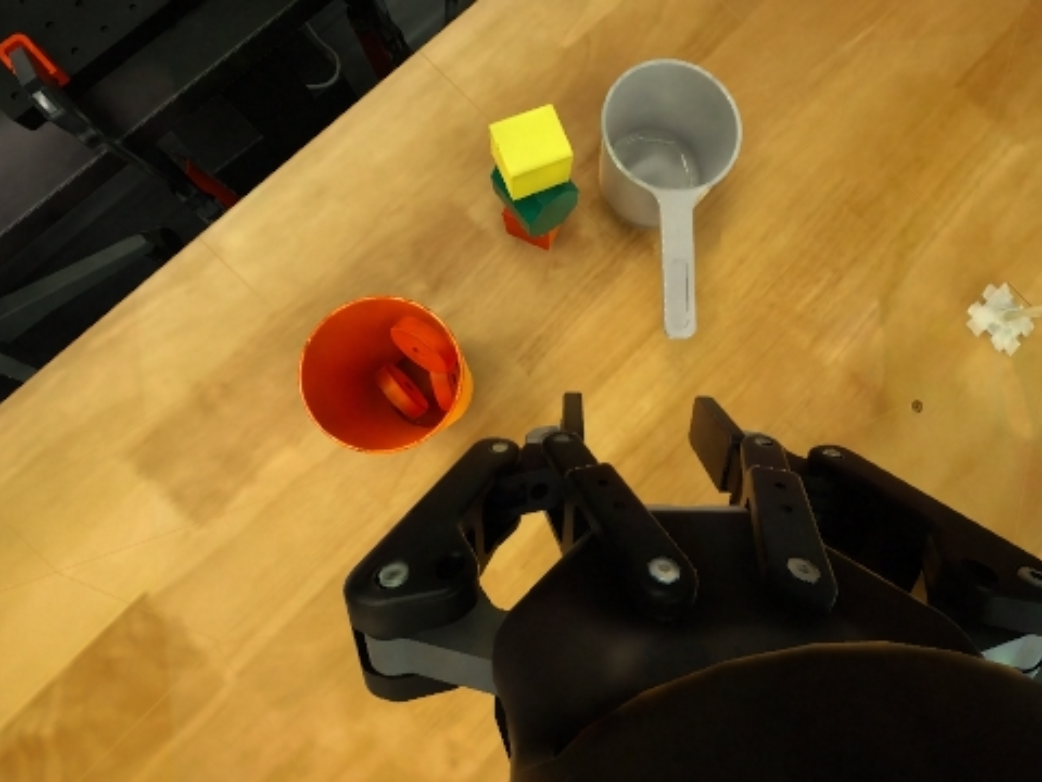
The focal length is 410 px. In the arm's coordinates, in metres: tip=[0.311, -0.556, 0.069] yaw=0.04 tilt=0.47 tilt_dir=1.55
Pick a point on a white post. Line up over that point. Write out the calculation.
White post: at (1008, 322)
Going straight down, the gripper lands at: (600, 416)
Offset right in the picture ~ 0.312 m
Offset up in the picture ~ 0.079 m
Picture right, in the arm's axes = (cos(yaw), sin(yaw)) = (cos(0.04), sin(0.04)) = (0.999, 0.040)
Picture up, in the arm's axes = (-sin(yaw), cos(yaw)) = (-0.040, 0.999)
Move = offset right * picture right + offset up * picture up = 0.312 * (0.999, 0.040) + 0.079 * (-0.040, 0.999) = (0.309, 0.091) m
Goal = tip + move = (0.311, -0.556) + (0.309, 0.091) = (0.620, -0.465) m
Distance to move = sqrt(0.309**2 + 0.091**2) = 0.322 m
Lined up already (within 0.02 m)? 0.322 >= 0.02, so no
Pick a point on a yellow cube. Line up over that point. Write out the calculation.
Yellow cube: at (519, 153)
Going straight down, the gripper lands at: (600, 416)
Offset right in the picture ~ -0.054 m
Offset up in the picture ~ 0.127 m
Picture right, in the arm's axes = (cos(yaw), sin(yaw)) = (cos(0.04), sin(0.04)) = (0.999, 0.040)
Picture up, in the arm's axes = (-sin(yaw), cos(yaw)) = (-0.040, 0.999)
Move = offset right * picture right + offset up * picture up = -0.054 * (0.999, 0.040) + 0.127 * (-0.040, 0.999) = (-0.059, 0.125) m
Goal = tip + move = (0.311, -0.556) + (-0.059, 0.125) = (0.252, -0.431) m
Distance to move = sqrt((-0.059)**2 + 0.125**2) = 0.138 m
Lined up already (within 0.02 m)? 0.138 >= 0.02, so no
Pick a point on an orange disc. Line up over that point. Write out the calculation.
Orange disc: at (391, 376)
Going straight down, the gripper lands at: (600, 416)
Offset right in the picture ~ -0.128 m
Offset up in the picture ~ 0.020 m
Picture right, in the arm's axes = (cos(yaw), sin(yaw)) = (cos(0.04), sin(0.04)) = (0.999, 0.040)
Picture up, in the arm's axes = (-sin(yaw), cos(yaw)) = (-0.040, 0.999)
Move = offset right * picture right + offset up * picture up = -0.128 * (0.999, 0.040) + 0.020 * (-0.040, 0.999) = (-0.129, 0.015) m
Goal = tip + move = (0.311, -0.556) + (-0.129, 0.015) = (0.182, -0.541) m
Distance to move = sqrt((-0.129)**2 + 0.015**2) = 0.130 m
Lined up already (within 0.02 m)? 0.130 >= 0.02, so no
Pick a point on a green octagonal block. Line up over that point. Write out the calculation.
Green octagonal block: at (556, 209)
Going straight down, the gripper lands at: (600, 416)
Offset right in the picture ~ -0.034 m
Offset up in the picture ~ 0.121 m
Picture right, in the arm's axes = (cos(yaw), sin(yaw)) = (cos(0.04), sin(0.04)) = (0.999, 0.040)
Picture up, in the arm's axes = (-sin(yaw), cos(yaw)) = (-0.040, 0.999)
Move = offset right * picture right + offset up * picture up = -0.034 * (0.999, 0.040) + 0.121 * (-0.040, 0.999) = (-0.039, 0.120) m
Goal = tip + move = (0.311, -0.556) + (-0.039, 0.120) = (0.272, -0.436) m
Distance to move = sqrt((-0.039)**2 + 0.120**2) = 0.126 m
Lined up already (within 0.02 m)? 0.126 >= 0.02, so no
